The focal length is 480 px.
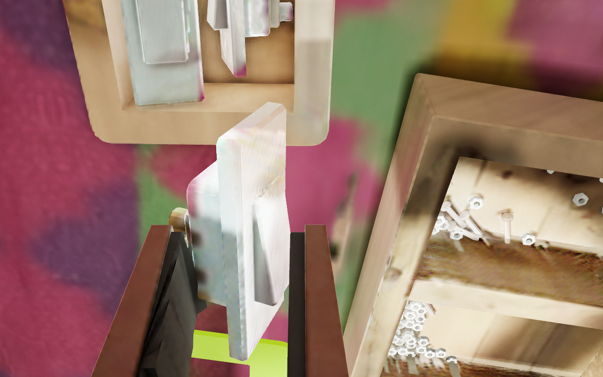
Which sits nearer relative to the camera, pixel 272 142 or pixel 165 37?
pixel 272 142

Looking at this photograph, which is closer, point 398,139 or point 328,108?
point 328,108

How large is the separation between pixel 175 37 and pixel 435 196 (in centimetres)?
10.2

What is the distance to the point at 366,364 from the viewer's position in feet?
0.721

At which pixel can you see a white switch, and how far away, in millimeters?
(247,22), 157 millimeters

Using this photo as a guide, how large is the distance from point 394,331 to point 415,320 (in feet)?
0.148

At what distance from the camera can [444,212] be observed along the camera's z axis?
21.3 centimetres

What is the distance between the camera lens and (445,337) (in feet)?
0.839

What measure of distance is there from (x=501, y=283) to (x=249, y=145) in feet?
0.479

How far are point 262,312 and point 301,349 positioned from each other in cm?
3.7

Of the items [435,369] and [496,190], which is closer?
[496,190]

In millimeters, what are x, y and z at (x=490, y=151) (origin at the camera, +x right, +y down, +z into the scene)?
(62, -12, 158)

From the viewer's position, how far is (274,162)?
0.103m

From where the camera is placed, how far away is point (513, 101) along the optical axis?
174 millimetres

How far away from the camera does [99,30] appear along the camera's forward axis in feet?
0.488

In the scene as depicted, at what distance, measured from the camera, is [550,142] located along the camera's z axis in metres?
0.155

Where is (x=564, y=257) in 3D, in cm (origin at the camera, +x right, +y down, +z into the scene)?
(11.8, 3.1, 21.6)

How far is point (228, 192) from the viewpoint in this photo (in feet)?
0.295
